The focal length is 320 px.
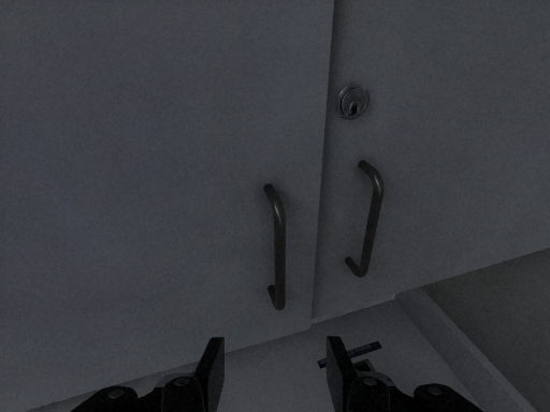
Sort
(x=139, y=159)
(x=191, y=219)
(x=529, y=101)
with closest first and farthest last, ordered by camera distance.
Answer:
(x=139, y=159) → (x=191, y=219) → (x=529, y=101)

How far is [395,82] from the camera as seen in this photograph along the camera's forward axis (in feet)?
0.735

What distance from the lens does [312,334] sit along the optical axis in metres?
0.867

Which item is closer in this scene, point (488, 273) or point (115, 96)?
point (115, 96)

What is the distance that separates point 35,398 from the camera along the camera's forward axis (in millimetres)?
270

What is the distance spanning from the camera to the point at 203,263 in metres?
0.246

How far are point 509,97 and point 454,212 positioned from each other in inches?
4.49

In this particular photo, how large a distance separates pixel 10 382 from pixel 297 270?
0.790ft

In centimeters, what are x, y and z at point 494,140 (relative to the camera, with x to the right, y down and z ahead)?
(19.5, -5.9, 28.7)

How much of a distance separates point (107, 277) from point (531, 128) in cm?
37.6

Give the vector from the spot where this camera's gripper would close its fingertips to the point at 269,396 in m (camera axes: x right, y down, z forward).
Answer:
(-0.014, 0.363, 0.584)

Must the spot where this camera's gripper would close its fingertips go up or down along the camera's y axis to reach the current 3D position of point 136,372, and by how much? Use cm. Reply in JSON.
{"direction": "down", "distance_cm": 7.9}

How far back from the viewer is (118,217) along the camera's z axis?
0.671ft

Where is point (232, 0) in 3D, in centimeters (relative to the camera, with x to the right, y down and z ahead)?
(-2.1, -10.2, 16.1)

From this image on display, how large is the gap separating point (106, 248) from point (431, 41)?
256 millimetres

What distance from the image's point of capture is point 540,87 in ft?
0.889

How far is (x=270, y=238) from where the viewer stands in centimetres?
25.2

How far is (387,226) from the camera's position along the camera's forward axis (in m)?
0.303

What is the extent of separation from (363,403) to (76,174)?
0.180 m

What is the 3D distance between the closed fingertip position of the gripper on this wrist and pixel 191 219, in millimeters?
109

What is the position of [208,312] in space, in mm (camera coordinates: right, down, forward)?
(-56, 91, 277)

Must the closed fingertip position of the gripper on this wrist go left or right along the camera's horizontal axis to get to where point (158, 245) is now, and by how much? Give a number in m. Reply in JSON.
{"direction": "left", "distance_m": 0.081}

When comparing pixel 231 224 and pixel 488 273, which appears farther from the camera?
pixel 488 273

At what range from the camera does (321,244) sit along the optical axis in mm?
287

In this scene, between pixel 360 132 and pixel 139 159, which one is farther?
pixel 360 132

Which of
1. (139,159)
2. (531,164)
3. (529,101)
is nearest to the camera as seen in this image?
(139,159)

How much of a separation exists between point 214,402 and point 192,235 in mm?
123
